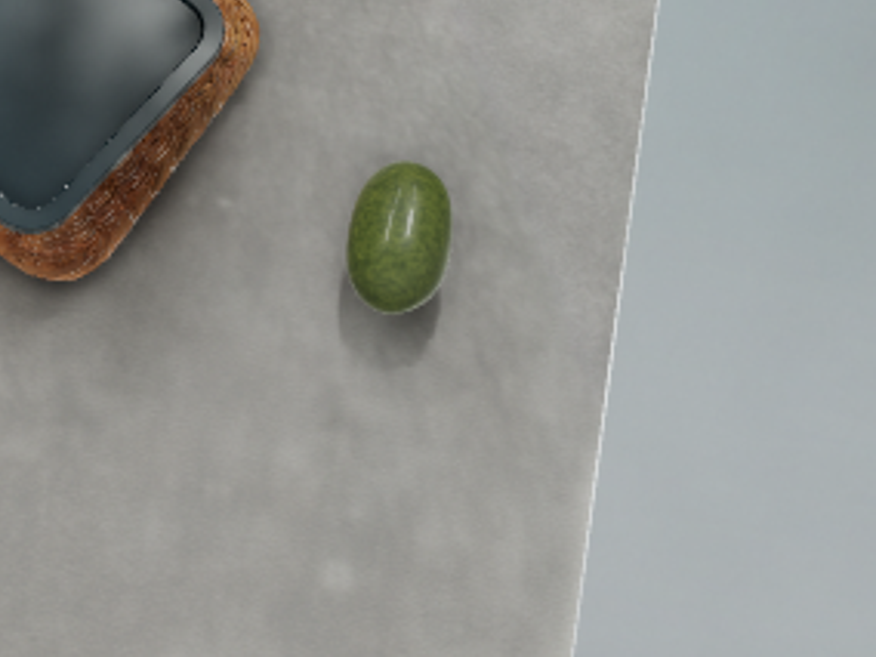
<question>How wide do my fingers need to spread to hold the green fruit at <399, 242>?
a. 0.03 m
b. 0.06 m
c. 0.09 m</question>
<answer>b</answer>
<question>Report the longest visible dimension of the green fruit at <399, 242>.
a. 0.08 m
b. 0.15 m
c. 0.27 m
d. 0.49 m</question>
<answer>a</answer>
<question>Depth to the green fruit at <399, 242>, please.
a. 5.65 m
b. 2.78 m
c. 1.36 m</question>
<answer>c</answer>
